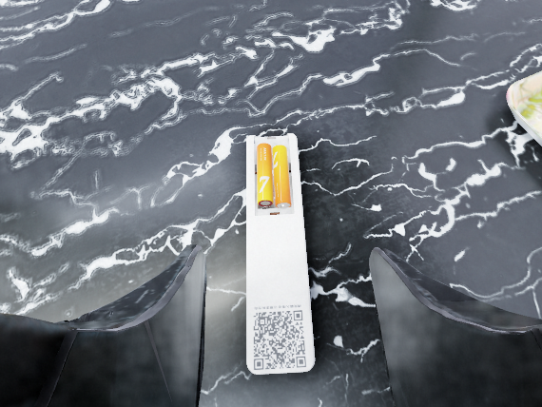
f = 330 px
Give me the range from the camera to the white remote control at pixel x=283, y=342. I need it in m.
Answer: Close to 0.171 metres.
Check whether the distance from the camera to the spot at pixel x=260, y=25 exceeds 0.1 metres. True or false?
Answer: true
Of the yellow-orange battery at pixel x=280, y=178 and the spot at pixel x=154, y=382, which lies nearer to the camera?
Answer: Should be the spot at pixel x=154, y=382.
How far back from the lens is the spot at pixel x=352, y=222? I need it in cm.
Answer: Depth: 22.1 centimetres.
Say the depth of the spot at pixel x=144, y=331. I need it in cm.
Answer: Approximately 7.0 centimetres.
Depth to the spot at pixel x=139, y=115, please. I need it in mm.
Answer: 272 millimetres.
